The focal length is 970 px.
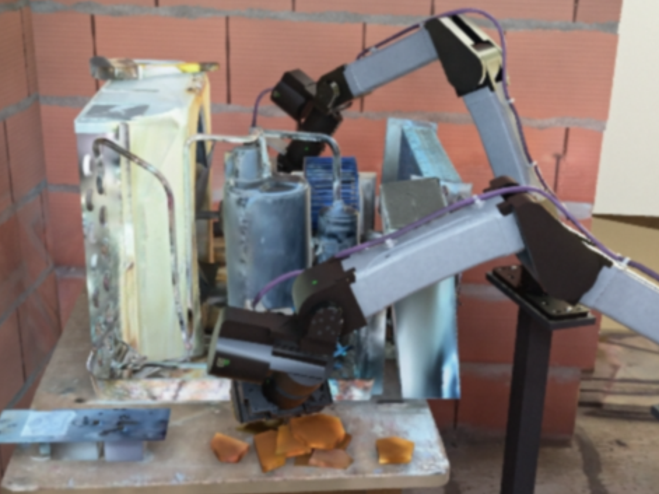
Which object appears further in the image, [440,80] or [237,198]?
[440,80]

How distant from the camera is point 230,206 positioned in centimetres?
120.5

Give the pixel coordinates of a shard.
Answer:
(266, 442)

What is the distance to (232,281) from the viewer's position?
4.056 feet

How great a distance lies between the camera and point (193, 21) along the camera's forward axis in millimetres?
2098

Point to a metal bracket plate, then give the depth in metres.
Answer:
[95,427], 1.103 metres

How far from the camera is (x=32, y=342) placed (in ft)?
7.31

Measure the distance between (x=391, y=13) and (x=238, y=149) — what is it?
96.8 centimetres

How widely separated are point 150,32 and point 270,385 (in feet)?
4.16

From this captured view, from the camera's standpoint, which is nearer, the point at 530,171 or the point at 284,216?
the point at 284,216

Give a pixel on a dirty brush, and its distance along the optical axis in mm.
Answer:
[122, 70], 1360 mm

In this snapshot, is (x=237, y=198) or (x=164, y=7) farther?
(x=164, y=7)

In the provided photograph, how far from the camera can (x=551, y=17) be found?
2026 millimetres

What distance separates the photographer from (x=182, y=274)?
1275 millimetres

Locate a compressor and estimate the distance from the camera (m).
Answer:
(266, 206), 1.184 m

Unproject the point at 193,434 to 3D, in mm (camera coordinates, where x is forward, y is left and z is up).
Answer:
(1164, 163, -226)

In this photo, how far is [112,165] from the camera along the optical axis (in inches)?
45.08

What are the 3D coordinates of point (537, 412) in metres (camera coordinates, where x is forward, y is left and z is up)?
(1.610, -0.349, -0.276)

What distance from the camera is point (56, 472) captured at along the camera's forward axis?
3.559 feet

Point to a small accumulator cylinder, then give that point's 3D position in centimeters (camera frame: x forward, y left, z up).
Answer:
(326, 237), at (122.6, 0.4, 1.2)

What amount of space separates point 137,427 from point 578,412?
1718 millimetres

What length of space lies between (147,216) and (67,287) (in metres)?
1.24
